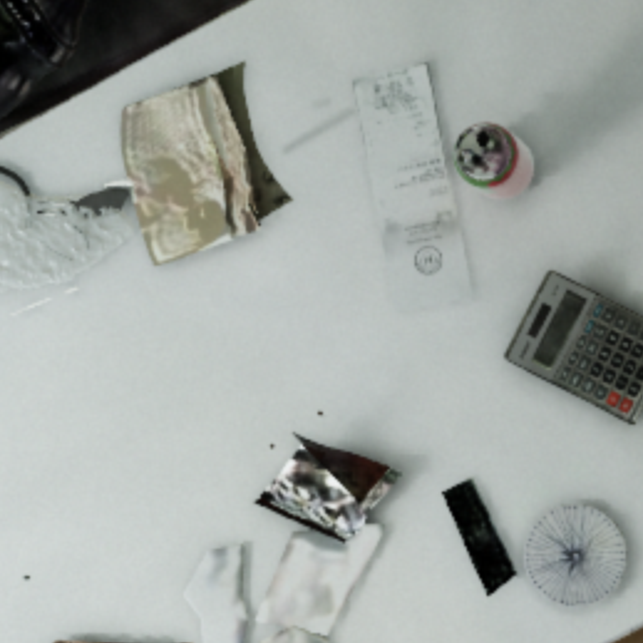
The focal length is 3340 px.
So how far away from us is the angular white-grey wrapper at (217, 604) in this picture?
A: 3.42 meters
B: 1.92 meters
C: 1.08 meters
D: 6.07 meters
A

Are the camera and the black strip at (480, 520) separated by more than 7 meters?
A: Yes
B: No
B

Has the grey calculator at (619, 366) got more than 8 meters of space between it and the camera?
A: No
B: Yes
A

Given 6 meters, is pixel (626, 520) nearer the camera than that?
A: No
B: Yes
B

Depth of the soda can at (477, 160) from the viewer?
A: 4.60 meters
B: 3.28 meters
B

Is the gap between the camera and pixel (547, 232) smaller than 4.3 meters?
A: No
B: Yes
B

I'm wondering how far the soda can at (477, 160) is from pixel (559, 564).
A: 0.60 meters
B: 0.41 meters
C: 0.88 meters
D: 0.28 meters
B

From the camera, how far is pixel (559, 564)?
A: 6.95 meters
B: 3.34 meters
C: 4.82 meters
B

